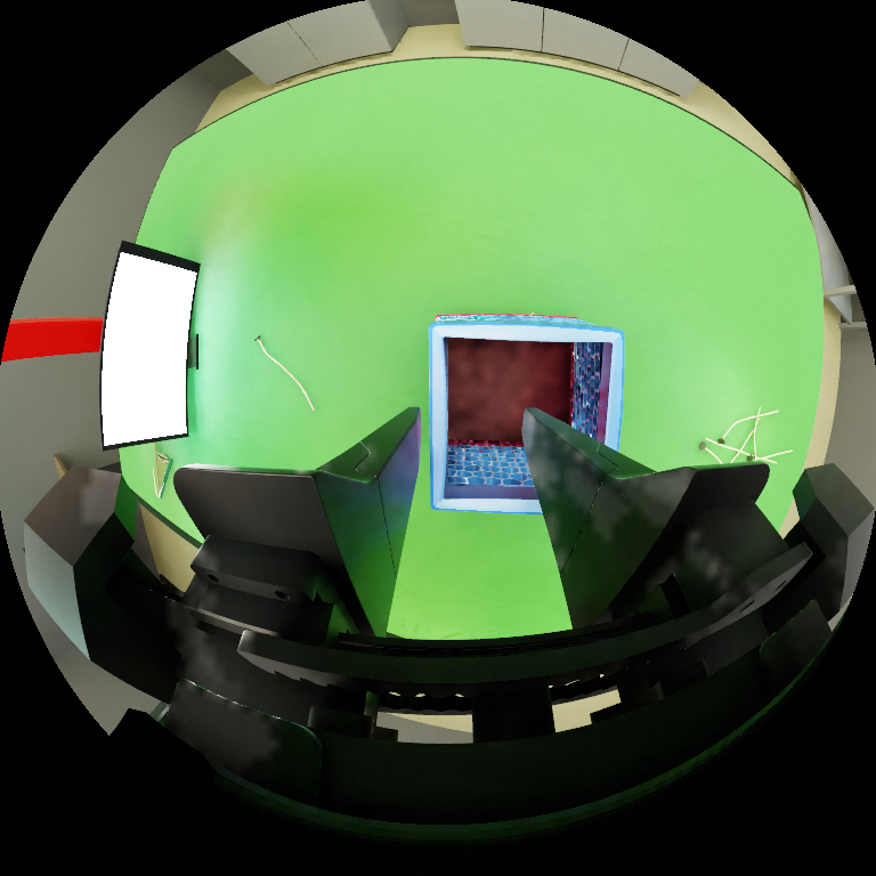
**Question:** Exercise: find the lateral displacement from the fingertips to the flat rectangular panel at pixel (139, 319). (in meters) Reply in plain English.
**Answer:** It's 0.403 m left.

**Question:** Is the surface at (639, 169) to the gripper's left or to its right? Reply in plain English.
**Answer:** For the surface at (639, 169), it's right.

**Question:** You're trying to reach the surface at (173, 351). Move left or right? Reply in plain English.
**Answer:** Left for the surface at (173, 351).

**Question:** whats the distance to the surface at (460, 467) from the gripper fingers
(in meters) Reply in plain English.
**Answer:** roughly 0.099 m

